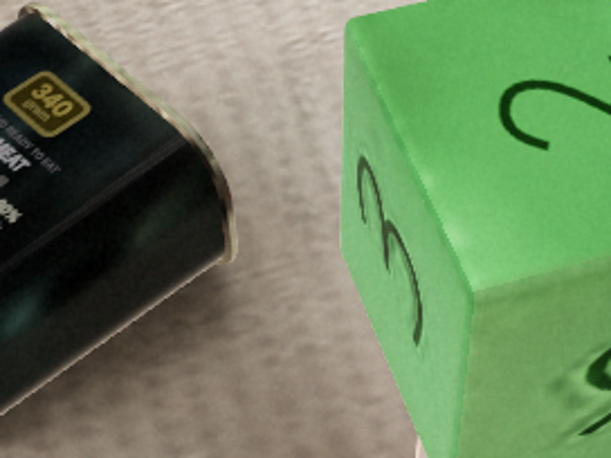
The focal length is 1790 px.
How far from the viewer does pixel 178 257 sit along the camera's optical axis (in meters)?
0.50

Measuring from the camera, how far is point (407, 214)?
33.7 centimetres

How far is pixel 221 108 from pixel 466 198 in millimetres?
265

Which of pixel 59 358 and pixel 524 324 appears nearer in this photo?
pixel 524 324

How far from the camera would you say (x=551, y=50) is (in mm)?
344

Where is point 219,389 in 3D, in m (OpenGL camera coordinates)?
(-0.025, -0.046, -0.508)

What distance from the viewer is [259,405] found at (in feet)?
1.65

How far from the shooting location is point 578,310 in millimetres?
322

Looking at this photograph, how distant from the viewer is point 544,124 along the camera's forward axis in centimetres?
33.2

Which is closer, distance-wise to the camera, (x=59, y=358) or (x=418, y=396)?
(x=418, y=396)

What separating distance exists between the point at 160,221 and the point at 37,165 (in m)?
0.04

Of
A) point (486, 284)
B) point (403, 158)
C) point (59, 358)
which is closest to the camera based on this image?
point (486, 284)

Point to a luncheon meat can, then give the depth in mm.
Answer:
(34,167), 486 mm

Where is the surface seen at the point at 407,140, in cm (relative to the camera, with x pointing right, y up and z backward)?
(1.9, 1.6, -33.0)

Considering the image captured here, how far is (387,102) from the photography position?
33.6 centimetres

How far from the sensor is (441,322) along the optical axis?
332 mm

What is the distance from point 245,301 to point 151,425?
0.05 meters

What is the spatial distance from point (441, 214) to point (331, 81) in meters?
0.27
